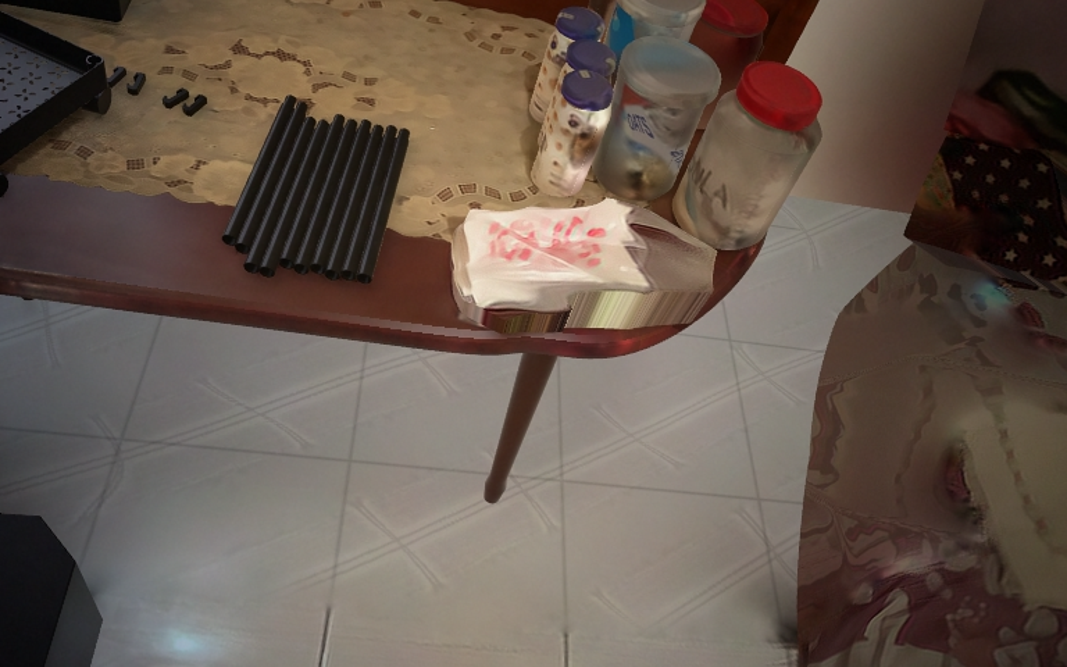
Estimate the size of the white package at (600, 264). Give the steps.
Physical size ≈ 29.3 cm
Endpoints: (451, 272), (715, 258)
Size in pixels = √((715 - 451)² + (272 - 258)²) = 264 px
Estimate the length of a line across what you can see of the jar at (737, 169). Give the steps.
Physical size ≈ 11.9 cm
Endpoints: (696, 150), (789, 194)
Size in pixels = √((789 - 696)² + (194 - 150)²) = 103 px
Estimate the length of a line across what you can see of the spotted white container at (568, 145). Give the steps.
Physical size ≈ 6.4 cm
Endpoints: (543, 136), (594, 154)
Size in pixels = √((594 - 543)² + (154 - 136)²) = 54 px
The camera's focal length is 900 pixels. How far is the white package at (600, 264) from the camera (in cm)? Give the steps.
Depth = focal length · physical size / size in pixels = 900 · 29.3 / 264 = 99.9 cm
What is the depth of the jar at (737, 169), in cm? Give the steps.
Depth = focal length · physical size / size in pixels = 900 · 11.9 / 103 = 104.0 cm
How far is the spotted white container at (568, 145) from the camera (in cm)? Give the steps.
Depth = focal length · physical size / size in pixels = 900 · 6.4 / 54 = 106.7 cm
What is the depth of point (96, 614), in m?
1.296
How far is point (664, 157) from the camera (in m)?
1.068
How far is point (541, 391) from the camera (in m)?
1.345
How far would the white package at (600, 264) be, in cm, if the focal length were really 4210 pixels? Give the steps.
Depth = focal length · physical size / size in pixels = 4210 · 29.3 / 264 = 467.2 cm
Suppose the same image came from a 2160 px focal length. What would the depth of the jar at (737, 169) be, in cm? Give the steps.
Depth = focal length · physical size / size in pixels = 2160 · 11.9 / 103 = 249.6 cm
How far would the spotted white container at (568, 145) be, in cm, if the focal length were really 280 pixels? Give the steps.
Depth = focal length · physical size / size in pixels = 280 · 6.4 / 54 = 33.2 cm
